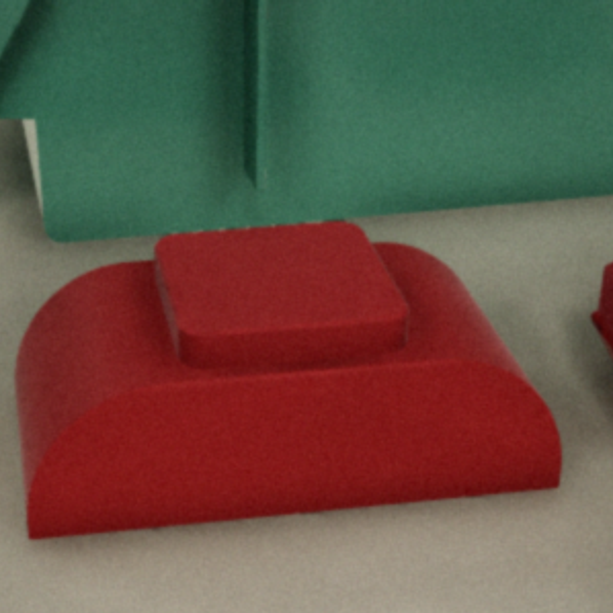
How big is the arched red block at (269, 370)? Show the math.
Actual span ≈ 5.8 cm
Opposite edges: (16, 395), (508, 347)
Apparent span = sqrt((508 - 16)^2 + (395 - 347)^2) = 494 px
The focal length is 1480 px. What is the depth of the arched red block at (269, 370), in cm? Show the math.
Depth = focal length * actual span / apparent span = 1480 * 5.8 / 494 = 17.4 cm
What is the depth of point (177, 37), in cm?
22.5
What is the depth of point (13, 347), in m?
0.210
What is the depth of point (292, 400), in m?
0.165
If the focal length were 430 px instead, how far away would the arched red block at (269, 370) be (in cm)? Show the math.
Depth = focal length * actual span / apparent span = 430 * 5.8 / 494 = 5.0 cm
